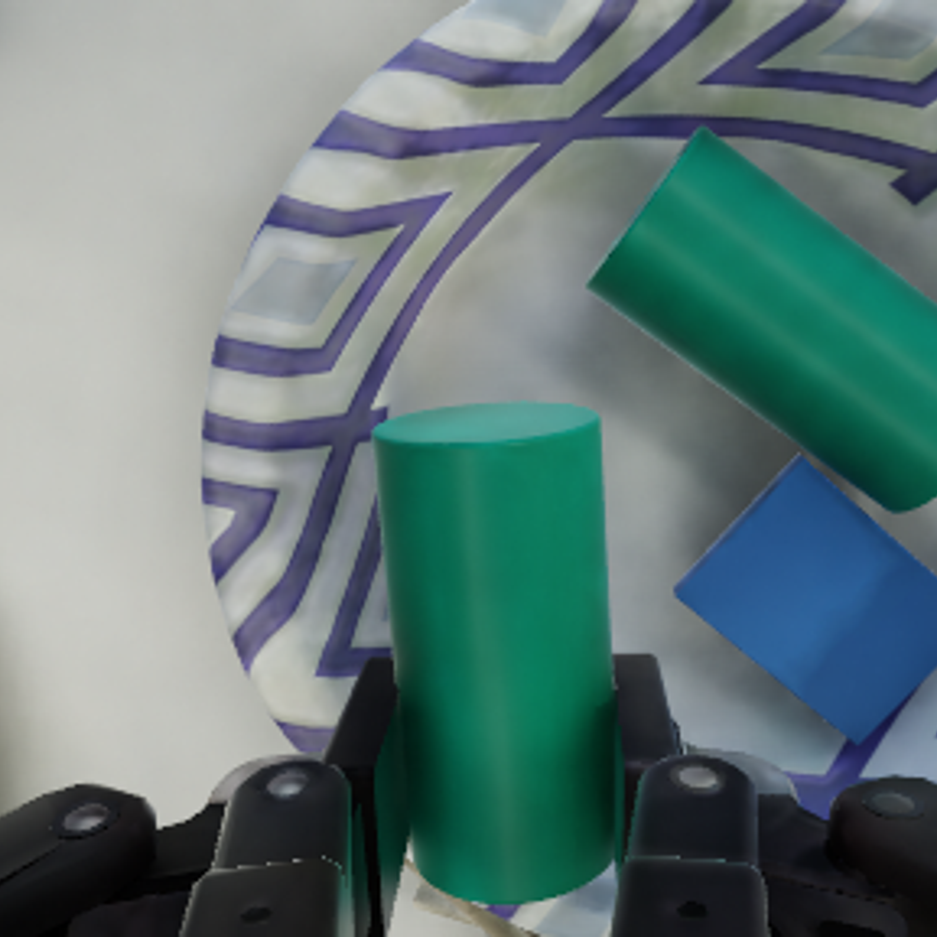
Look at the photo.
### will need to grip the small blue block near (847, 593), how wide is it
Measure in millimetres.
29 mm

